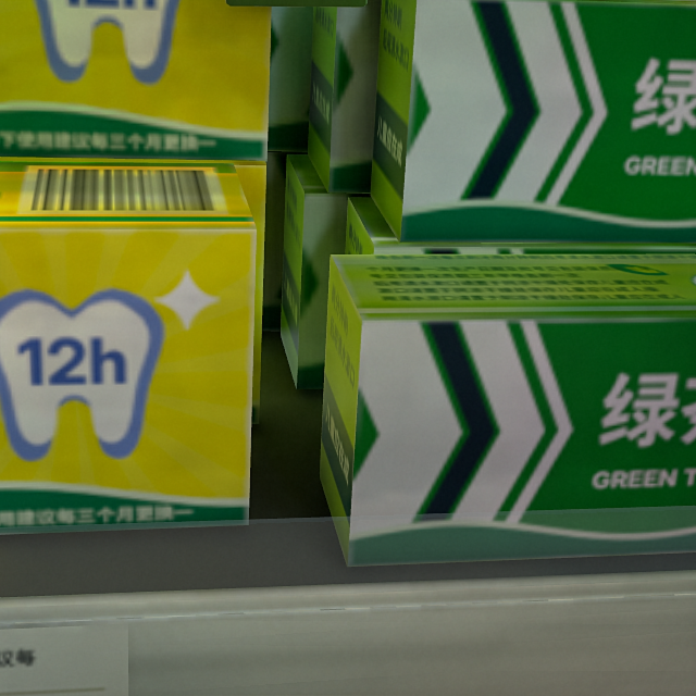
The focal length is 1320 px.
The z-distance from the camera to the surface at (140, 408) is 21.9 cm.
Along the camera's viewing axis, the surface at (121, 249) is 20.8 cm out.
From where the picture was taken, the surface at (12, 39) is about 23.4 cm away.
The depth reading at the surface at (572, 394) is 21.4 cm.
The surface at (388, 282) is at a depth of 22.0 cm.
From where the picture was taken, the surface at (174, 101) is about 24.3 cm away.
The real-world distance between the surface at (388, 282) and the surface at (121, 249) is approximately 4.4 cm.
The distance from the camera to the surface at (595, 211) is 24.3 cm.
